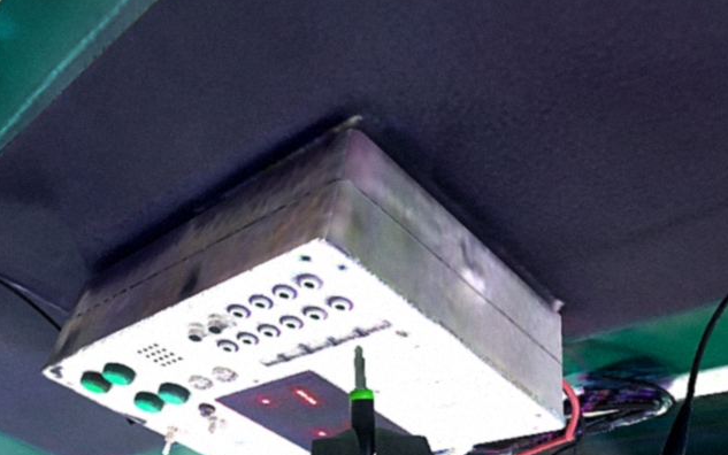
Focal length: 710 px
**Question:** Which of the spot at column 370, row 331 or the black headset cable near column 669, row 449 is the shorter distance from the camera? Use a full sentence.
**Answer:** Comparing how far the spot at column 370, row 331 and the black headset cable near column 669, row 449 are from the camera, the nearer is the black headset cable near column 669, row 449.

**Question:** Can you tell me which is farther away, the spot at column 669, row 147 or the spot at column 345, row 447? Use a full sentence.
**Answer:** Given the spot at column 669, row 147 and the spot at column 345, row 447, the farther one from the lens is the spot at column 669, row 147.

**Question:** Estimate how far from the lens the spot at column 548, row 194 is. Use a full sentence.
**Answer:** The camera's distance to the spot at column 548, row 194 comes out to 12.6 inches.

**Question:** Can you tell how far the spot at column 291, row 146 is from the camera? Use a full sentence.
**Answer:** From the viewpoint of this photo, the spot at column 291, row 146 is 12.7 inches away.

